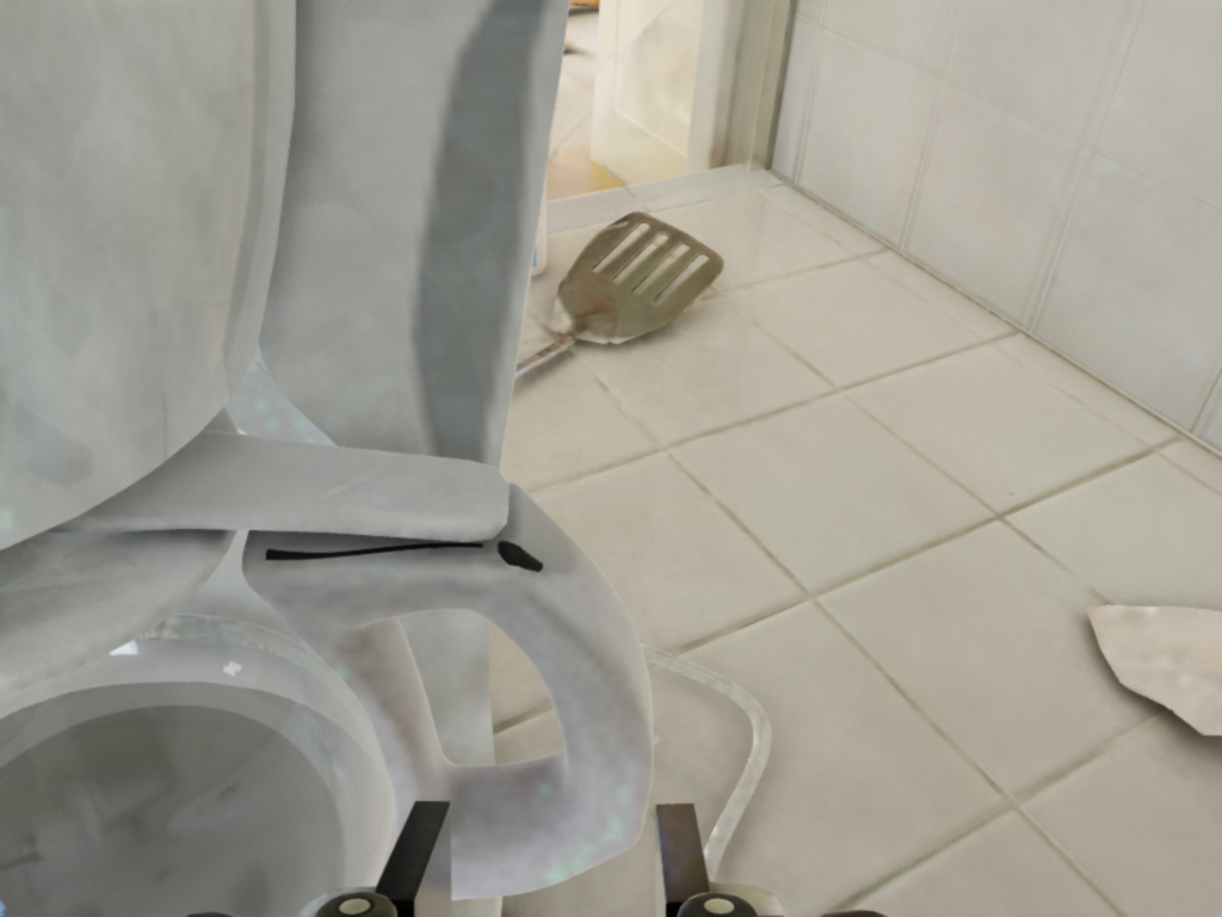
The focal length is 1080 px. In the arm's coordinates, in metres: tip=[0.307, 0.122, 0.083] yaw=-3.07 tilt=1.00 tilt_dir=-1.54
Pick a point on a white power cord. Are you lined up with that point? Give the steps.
White power cord: at (757, 762)
Spot straight below the gripper: below the image
Offset right in the image ≈ 0.063 m
Offset up in the image ≈ 0.097 m
Image right, in the arm's axes = (cos(yaw), sin(yaw)) = (cos(-3.07), sin(-3.07)) = (-0.997, -0.072)
Image up, in the arm's axes = (-sin(yaw), cos(yaw)) = (0.072, -0.997)
Move = offset right × image right + offset up × image up = 0.063 × (-0.997, -0.072) + 0.097 × (0.072, -0.997) = (-0.056, -0.101) m
New position = tip + move = (0.307, 0.122) + (-0.056, -0.101) = (0.251, 0.021) m
Length of the move = √((-0.056)² + (-0.101)²) = 0.115 m
Lined up (within 0.02 m)? 0.115 ≥ 0.02, so no
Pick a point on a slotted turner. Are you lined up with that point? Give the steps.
Slotted turner: at (627, 314)
Spot straight below the gripper: below the image
Offset right in the image ≈ 0.027 m
Offset up in the image ≈ 0.409 m
Image right, in the arm's axes = (cos(yaw), sin(yaw)) = (cos(-3.07), sin(-3.07)) = (-0.997, -0.072)
Image up, in the arm's axes = (-sin(yaw), cos(yaw)) = (0.072, -0.997)
Move = offset right × image right + offset up × image up = 0.027 × (-0.997, -0.072) + 0.409 × (0.072, -0.997) = (0.003, -0.410) m
New position = tip + move = (0.307, 0.122) + (0.003, -0.410) = (0.310, -0.288) m
Length of the move = √(0.003² + (-0.410)²) = 0.410 m
Lined up (within 0.02 m)? 0.410 ≥ 0.02, so no
